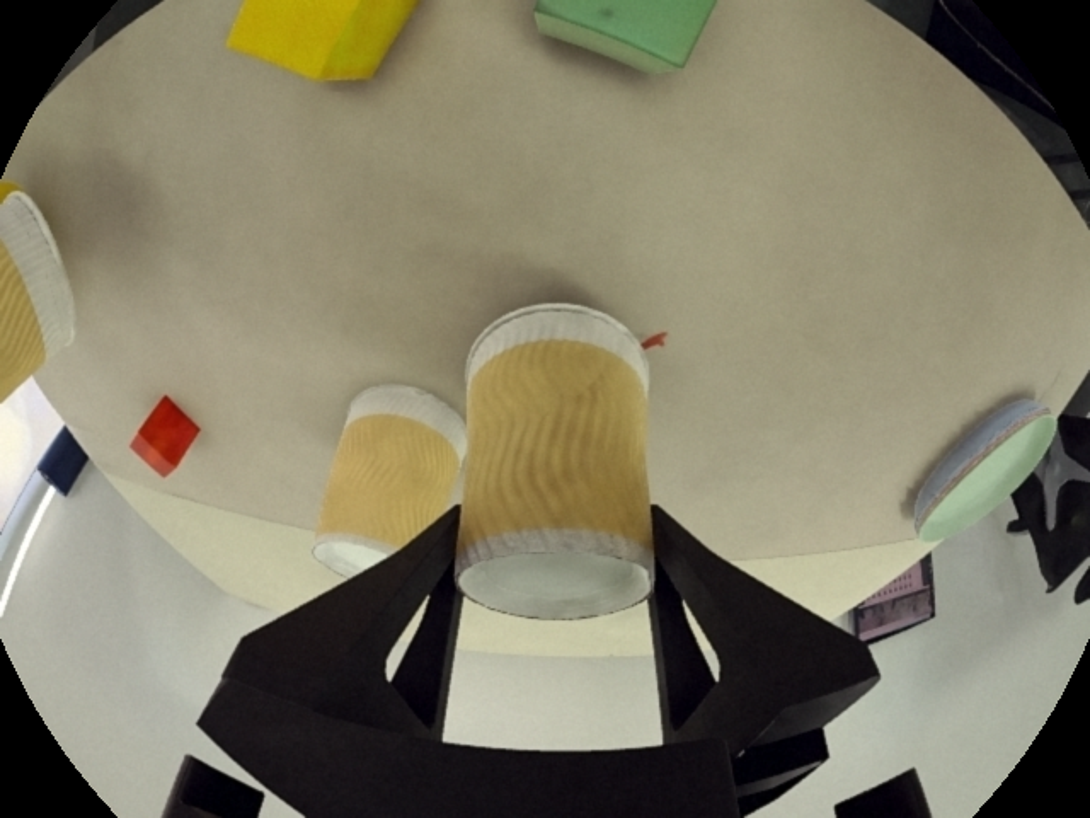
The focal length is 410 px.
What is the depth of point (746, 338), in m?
0.17
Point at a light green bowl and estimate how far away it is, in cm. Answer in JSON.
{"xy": [946, 522], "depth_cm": 27.8}
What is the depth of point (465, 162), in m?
0.12
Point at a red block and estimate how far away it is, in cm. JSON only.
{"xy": [174, 425], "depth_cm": 20.4}
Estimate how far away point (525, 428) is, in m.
0.10
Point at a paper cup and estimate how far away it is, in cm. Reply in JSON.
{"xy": [525, 503], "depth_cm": 8.8}
